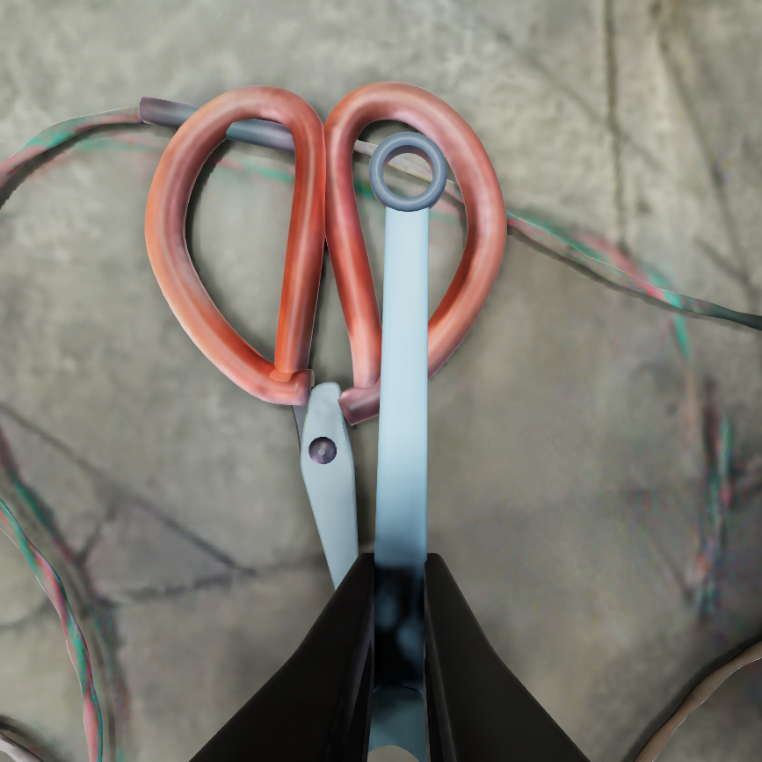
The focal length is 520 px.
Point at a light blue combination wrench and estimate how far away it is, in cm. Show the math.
Location: (405, 475)
Opposite edges: (407, 132), (407, 750)
Apparent size = 750 − 132 = 618 px
True size ≈ 11.3 cm
Distance = focal length × true size / apparent size = 520 × 11.3 / 618 = 9.5 cm
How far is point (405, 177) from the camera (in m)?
0.175
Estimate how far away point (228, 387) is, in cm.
18.0
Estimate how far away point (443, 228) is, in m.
0.177
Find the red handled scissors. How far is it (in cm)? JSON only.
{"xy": [327, 407], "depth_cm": 16.9}
